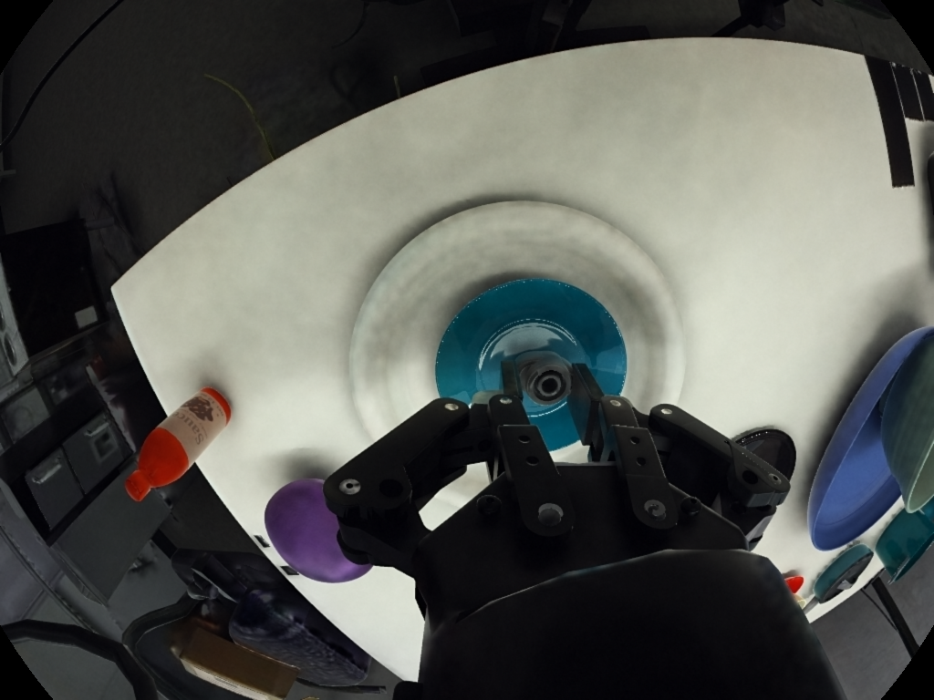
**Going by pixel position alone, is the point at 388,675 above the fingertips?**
No.

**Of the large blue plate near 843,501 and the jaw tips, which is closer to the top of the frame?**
The jaw tips are nearer the top of the frame than the large blue plate near 843,501.

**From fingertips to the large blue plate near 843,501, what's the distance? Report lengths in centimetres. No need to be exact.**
40 centimetres, roughly.

